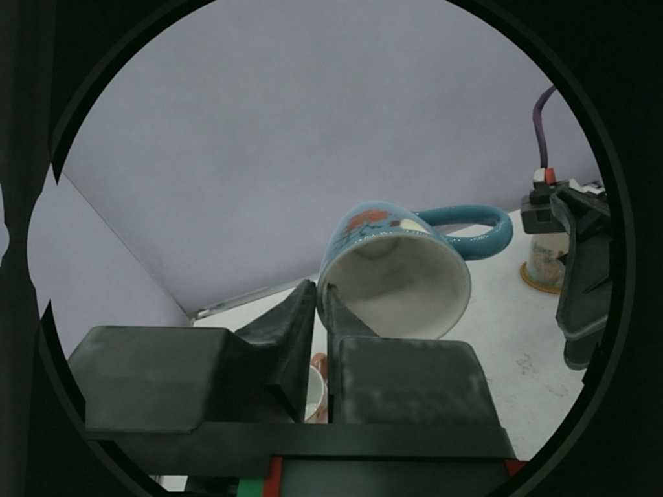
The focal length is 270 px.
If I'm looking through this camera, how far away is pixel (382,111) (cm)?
54.2 cm
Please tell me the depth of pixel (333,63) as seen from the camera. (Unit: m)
0.478 m
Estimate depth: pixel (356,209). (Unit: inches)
7.3 in
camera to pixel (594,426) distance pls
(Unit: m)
0.012 m
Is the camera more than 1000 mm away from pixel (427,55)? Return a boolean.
false
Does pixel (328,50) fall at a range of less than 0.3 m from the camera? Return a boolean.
false
